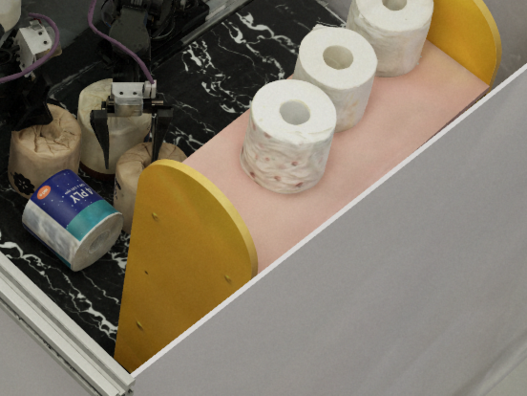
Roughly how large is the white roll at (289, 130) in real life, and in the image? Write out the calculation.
Actual size ≈ 15.1 cm
Edge pixels: (275, 192), (301, 80)
Apparent size = √((301 - 275)² + (192 - 80)²) = 115 px
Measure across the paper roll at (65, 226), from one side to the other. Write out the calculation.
Actual size ≈ 10.9 cm
Edge pixels: (47, 247), (96, 193)
Apparent size = √((96 - 47)² + (247 - 193)²) = 73 px
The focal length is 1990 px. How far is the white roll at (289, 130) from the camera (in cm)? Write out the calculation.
Distance = focal length · actual size / apparent size = 1990 · 15.1 / 115 = 261.3 cm
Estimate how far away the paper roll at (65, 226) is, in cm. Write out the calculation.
Distance = focal length · actual size / apparent size = 1990 · 10.9 / 73 = 297.1 cm
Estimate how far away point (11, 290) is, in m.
1.85
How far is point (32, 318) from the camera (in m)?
1.83
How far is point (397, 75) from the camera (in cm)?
275.5
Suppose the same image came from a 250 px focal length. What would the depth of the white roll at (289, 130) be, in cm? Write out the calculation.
Distance = focal length · actual size / apparent size = 250 · 15.1 / 115 = 32.8 cm
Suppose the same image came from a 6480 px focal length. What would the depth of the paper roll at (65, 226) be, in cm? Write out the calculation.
Distance = focal length · actual size / apparent size = 6480 · 10.9 / 73 = 967.6 cm
